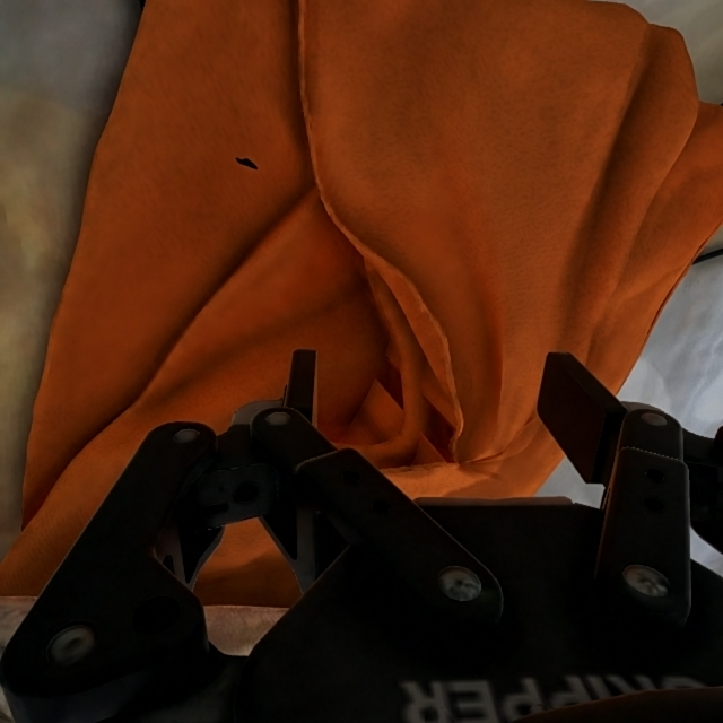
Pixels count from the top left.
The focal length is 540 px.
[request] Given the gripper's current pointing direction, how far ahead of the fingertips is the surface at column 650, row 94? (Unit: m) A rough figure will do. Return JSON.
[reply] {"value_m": 0.08}
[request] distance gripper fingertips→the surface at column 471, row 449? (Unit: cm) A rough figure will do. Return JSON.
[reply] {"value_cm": 5}
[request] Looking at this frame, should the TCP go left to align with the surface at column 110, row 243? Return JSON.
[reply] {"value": true}
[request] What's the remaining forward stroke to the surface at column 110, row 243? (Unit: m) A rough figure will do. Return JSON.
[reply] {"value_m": 0.07}
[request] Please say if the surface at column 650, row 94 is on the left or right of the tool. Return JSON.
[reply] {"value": "right"}
